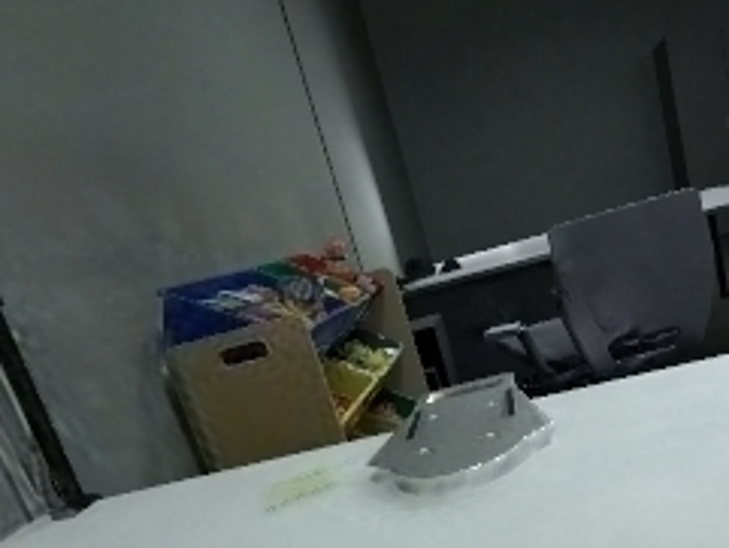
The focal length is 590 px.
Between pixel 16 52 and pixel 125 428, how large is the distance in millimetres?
751

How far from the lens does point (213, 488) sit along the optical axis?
0.72 meters

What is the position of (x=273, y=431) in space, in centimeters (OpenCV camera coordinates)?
(-15.9, 31.6, 112.5)

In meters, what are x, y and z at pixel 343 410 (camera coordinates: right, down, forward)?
(-0.031, 0.314, 1.274)

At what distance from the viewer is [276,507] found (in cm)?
59.4

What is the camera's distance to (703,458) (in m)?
0.41

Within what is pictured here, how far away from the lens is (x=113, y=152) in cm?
152.8

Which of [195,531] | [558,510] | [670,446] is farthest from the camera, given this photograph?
[195,531]

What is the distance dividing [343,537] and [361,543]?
0.03 metres

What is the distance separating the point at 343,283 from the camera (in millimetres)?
1687

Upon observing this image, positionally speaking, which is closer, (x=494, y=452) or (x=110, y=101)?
(x=494, y=452)

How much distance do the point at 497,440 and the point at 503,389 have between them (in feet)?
0.53

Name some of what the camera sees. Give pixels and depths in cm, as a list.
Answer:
- chair (609,264): 146.7 cm
- grey plate (494,419): 59.0 cm

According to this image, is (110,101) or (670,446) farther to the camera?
(110,101)

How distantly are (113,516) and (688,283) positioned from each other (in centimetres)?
136.4

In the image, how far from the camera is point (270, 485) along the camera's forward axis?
0.66m

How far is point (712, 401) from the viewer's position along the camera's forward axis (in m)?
0.50

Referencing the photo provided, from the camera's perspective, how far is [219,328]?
3.810 ft
